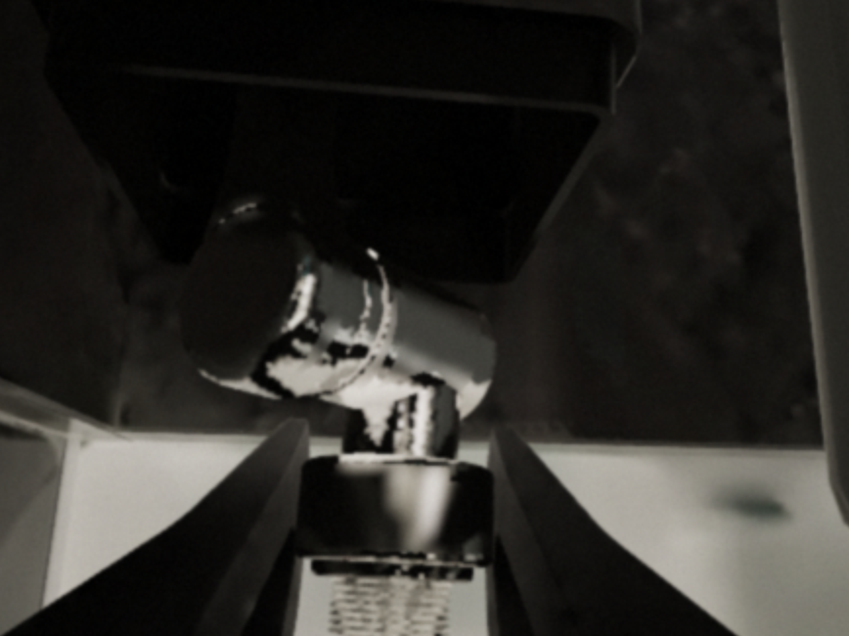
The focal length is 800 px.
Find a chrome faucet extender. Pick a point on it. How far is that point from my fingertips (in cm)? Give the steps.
Where the fingertips would meet: at (399, 456), depth ≈ 11.5 cm
Chrome faucet extender: at (280, 212), depth ≈ 8.9 cm
Ahead = object depth − fingertip depth = 8.9 − 11.5 = -2.6 cm
Right of the fingertips ≈ -1.2 cm
Down from the fingertips ≈ -3.2 cm
Total distance = √(ahead² + right² + down²) = √((-2.6)² + (-1.2)² + (-3.2)²) = 4.3 cm
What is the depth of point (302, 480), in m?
0.103
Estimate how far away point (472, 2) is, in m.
0.084
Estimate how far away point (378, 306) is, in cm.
9.4
